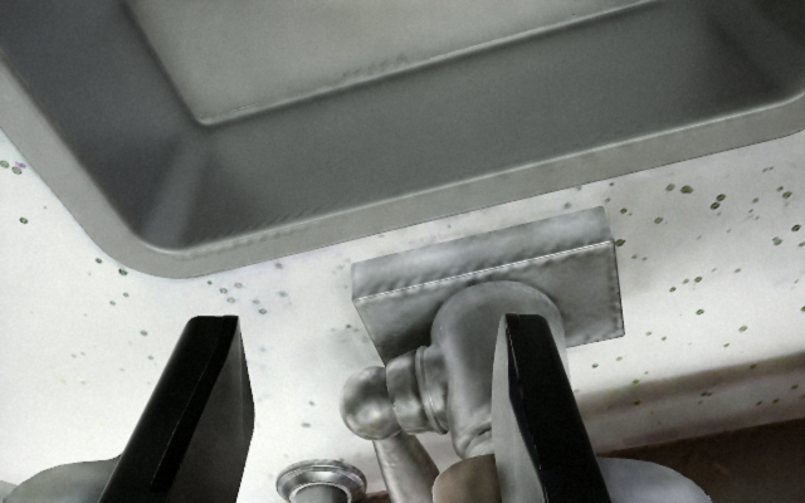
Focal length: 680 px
**Give the along-axis distance from the fingertip plane to the tap lever.**
About 3.5 inches.

**Is the spot at (315, 155) positioned to the left or right of the gripper in this frame?**
Left, no doubt.

**Does pointing the jaws straight at the tap lever require an upward or a downward shift in the gripper camera image?**
Down, as the camera sees it.

**Tell me how to nudge the arm so it's aiming right at the spot at (793, 420).**
Jog 7.5 inches right and 6.3 inches down.

**Tell me the sideways distance I'd have to cover to line up with the spot at (180, 249).**
2.9 inches left, more or less.

**What's the distance to the spot at (180, 249) from the camera position?**
About 9.4 inches.

